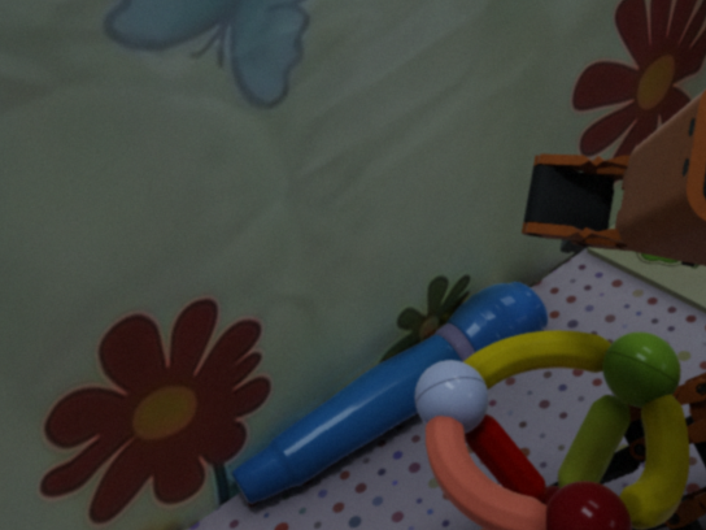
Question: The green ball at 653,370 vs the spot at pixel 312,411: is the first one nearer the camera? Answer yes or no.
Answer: yes

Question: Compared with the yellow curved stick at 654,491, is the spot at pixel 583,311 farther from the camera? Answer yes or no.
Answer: yes

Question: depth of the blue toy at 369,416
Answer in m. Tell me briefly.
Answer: Looks like 0.637m.

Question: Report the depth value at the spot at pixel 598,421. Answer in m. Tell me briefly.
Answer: 0.463m from the camera.

